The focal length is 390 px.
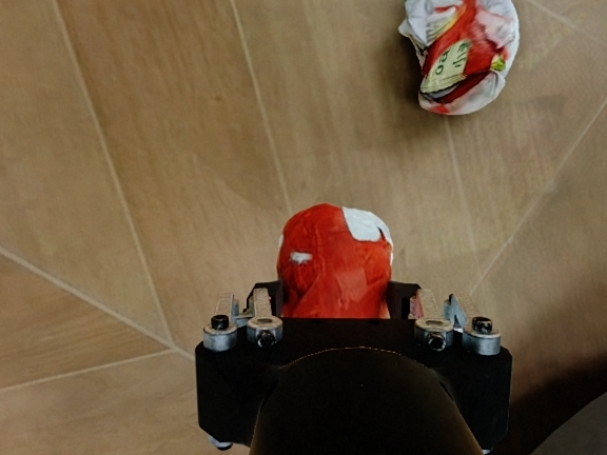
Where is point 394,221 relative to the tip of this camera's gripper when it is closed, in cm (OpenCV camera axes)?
(5.9, -3.7, 10.0)

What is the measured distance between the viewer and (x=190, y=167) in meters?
0.334

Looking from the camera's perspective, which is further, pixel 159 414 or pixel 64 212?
pixel 159 414

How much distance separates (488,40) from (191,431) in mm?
413

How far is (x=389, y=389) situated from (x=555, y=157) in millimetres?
319

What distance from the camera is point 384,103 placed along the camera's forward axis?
12.49 inches

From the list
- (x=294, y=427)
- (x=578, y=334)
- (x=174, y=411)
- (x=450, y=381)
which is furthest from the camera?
(x=174, y=411)

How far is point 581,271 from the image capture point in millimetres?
332

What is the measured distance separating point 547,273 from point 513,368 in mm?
89

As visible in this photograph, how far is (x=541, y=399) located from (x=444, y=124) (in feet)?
0.848

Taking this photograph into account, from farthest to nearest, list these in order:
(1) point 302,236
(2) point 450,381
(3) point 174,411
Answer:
1. (3) point 174,411
2. (1) point 302,236
3. (2) point 450,381

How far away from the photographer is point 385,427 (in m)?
0.062

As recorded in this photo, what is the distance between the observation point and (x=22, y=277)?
0.360 metres

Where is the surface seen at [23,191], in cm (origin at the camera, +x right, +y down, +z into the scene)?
(-24.9, -3.3, 34.6)

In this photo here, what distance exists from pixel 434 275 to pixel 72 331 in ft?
1.105

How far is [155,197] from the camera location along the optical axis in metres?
0.340

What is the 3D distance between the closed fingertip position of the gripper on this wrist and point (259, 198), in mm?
130

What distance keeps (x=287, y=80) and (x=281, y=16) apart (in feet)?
0.160

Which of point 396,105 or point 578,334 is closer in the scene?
point 396,105

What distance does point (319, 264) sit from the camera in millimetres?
197

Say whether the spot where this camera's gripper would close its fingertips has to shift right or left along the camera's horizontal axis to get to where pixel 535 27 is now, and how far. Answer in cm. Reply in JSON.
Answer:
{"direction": "right", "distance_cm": 15.9}

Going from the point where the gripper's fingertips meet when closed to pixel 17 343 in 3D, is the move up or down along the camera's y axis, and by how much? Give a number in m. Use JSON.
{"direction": "down", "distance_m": 0.080}

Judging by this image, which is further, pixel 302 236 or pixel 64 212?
pixel 64 212

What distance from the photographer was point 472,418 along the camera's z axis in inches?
3.94

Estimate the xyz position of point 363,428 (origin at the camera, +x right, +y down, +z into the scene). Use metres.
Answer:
(0.009, 0.031, 0.061)

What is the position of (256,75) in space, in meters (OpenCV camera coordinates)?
(-0.038, -0.124, 0.319)

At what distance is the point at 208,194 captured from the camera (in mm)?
337
